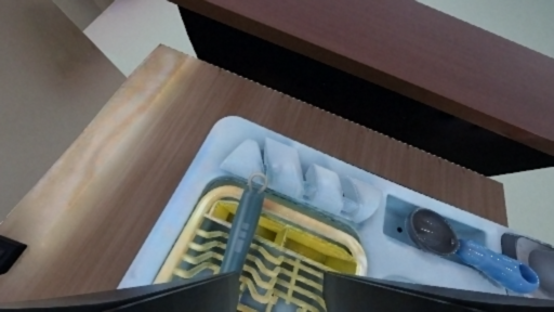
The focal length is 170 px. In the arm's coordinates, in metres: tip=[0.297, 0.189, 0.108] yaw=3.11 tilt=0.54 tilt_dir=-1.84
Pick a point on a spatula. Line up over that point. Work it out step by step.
Spatula: at (234, 261)
Going straight down, the gripper lands at: (264, 243)
Gap right in the picture ~ -0.023 m
Gap up in the picture ~ 0.000 m
Picture right, in the arm's axes = (cos(yaw), sin(yaw)) = (cos(3.11), sin(3.11)) = (-1.000, 0.032)
Picture up, in the arm's axes = (-sin(yaw), cos(yaw)) = (-0.032, -1.000)
Move = gap right * picture right + gap up * picture up = -0.023 * (-1.000, 0.032) + 0.000 * (-0.032, -1.000) = (0.023, -0.001) m
Goal = tip + move = (0.297, 0.189) + (0.023, -0.001) = (0.320, 0.188) m
Length of the move = sqrt(0.023**2 + (-0.001)**2) = 0.023 m
Lined up before the move (within 0.02 m)? 0.023 >= 0.02, so no
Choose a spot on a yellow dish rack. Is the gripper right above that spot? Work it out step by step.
Yellow dish rack: at (308, 249)
Going straight down, the gripper lands at: (264, 243)
Gap right in the picture ~ 0.040 m
Gap up in the picture ~ -0.004 m
Picture right, in the arm's axes = (cos(yaw), sin(yaw)) = (cos(3.11), sin(3.11)) = (-1.000, 0.032)
Picture up, in the arm's axes = (-sin(yaw), cos(yaw)) = (-0.032, -1.000)
Move = gap right * picture right + gap up * picture up = 0.040 * (-1.000, 0.032) + (-0.004) * (-0.032, -1.000) = (-0.040, 0.005) m
Goal = tip + move = (0.297, 0.189) + (-0.040, 0.005) = (0.257, 0.194) m
Length of the move = sqrt((-0.040)**2 + 0.005**2) = 0.040 m
Lined up (within 0.02 m)? 0.040 >= 0.02, so no
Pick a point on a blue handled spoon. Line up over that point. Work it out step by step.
Blue handled spoon: at (434, 234)
Going straight down, the gripper lands at: (264, 243)
Gap right in the picture ~ 0.145 m
Gap up in the picture ~ 0.011 m
Picture right, in the arm's axes = (cos(yaw), sin(yaw)) = (cos(3.11), sin(3.11)) = (-1.000, 0.032)
Picture up, in the arm's axes = (-sin(yaw), cos(yaw)) = (-0.032, -1.000)
Move = gap right * picture right + gap up * picture up = 0.145 * (-1.000, 0.032) + 0.011 * (-0.032, -1.000) = (-0.145, -0.006) m
Goal = tip + move = (0.297, 0.189) + (-0.145, -0.006) = (0.152, 0.183) m
Length of the move = sqrt((-0.145)**2 + (-0.006)**2) = 0.145 m
Lined up before the move (within 0.02 m)? 0.145 >= 0.02, so no
